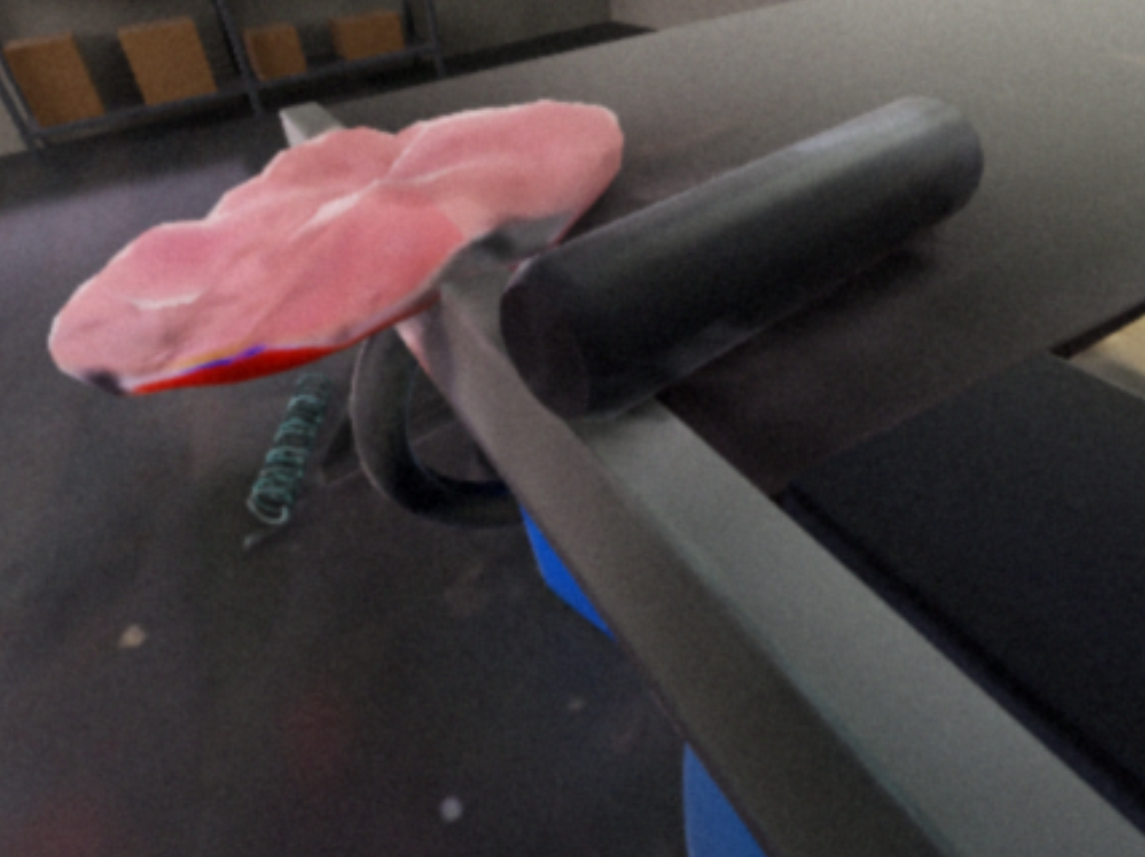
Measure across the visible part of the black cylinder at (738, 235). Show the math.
True size ≈ 3.4 cm
Opposite edges: (714, 180), (776, 321)
Size in pixels = √((776 − 714)² + (321 − 180)²) = 154 px
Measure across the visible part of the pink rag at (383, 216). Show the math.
True size ≈ 19.6 cm
Opposite edges: (59, 366), (609, 113)
Size in pixels = √((609 − 59)² + (366 − 113)²) = 605 px
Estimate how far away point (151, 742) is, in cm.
93.8
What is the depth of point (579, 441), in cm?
13.9
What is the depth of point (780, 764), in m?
0.106
